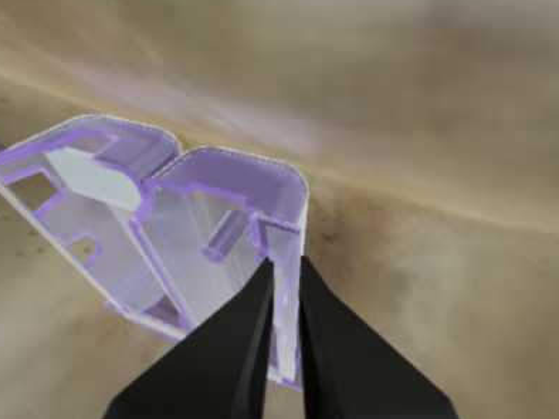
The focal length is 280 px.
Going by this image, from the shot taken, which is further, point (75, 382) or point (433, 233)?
point (75, 382)

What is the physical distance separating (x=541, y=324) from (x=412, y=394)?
17.7 centimetres

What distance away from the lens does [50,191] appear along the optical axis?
292 mm

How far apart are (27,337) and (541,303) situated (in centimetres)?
41.2

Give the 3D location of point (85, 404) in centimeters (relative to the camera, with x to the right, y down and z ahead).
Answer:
(-15.3, 15.6, 23.4)

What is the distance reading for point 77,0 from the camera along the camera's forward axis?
6.8 cm

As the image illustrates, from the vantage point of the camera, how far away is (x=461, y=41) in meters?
0.041

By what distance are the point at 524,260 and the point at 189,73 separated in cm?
21.6

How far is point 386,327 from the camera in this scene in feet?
0.875

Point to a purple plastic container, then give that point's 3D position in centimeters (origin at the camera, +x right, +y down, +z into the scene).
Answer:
(159, 206), at (-6.0, -0.1, 14.7)

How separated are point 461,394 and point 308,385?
0.187m

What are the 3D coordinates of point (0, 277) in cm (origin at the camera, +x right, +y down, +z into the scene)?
(-25.7, 6.4, 27.8)

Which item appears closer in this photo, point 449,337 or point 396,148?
point 396,148

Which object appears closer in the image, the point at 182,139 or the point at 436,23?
the point at 436,23

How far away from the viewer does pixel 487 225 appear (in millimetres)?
180

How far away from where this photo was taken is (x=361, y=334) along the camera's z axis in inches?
2.35

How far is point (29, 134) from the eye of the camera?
26.6 centimetres

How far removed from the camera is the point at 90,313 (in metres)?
0.303
